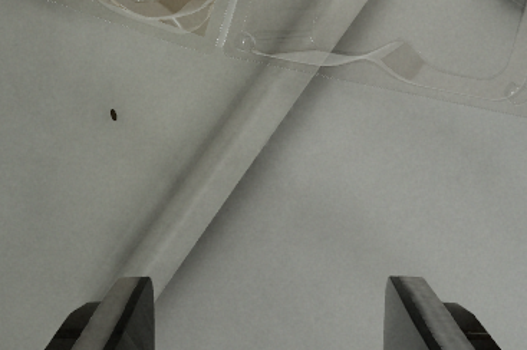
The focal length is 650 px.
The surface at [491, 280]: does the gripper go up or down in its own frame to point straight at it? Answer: down
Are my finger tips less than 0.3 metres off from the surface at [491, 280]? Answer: Yes
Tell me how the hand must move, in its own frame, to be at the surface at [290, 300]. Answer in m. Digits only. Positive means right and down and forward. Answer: [0.016, 0.068, 0.166]
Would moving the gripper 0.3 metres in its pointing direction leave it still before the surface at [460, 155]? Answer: No
